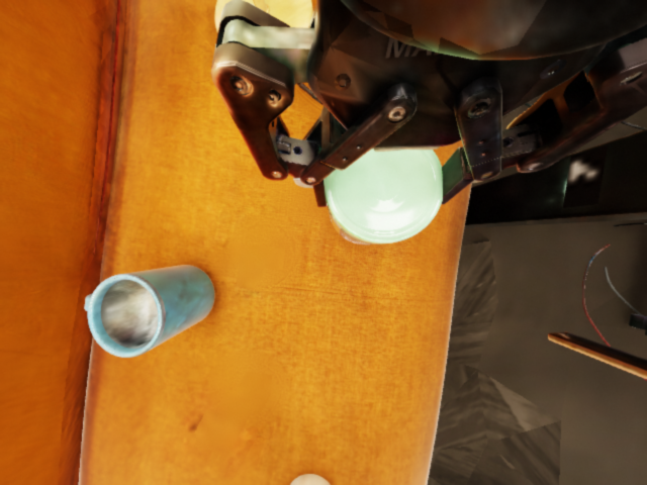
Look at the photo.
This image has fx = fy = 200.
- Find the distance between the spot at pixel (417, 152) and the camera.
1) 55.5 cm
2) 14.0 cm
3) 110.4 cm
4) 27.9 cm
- 2) 14.0 cm
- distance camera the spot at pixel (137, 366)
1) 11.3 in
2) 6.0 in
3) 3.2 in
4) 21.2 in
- 1) 11.3 in
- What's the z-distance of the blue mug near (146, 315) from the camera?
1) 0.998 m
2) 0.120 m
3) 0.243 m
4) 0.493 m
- 3) 0.243 m
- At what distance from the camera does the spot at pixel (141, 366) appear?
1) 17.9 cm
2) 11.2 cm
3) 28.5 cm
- 3) 28.5 cm
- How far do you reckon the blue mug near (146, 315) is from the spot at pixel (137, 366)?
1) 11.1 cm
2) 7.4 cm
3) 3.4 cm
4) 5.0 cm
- 1) 11.1 cm
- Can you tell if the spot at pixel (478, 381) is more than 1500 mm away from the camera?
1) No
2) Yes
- 1) No
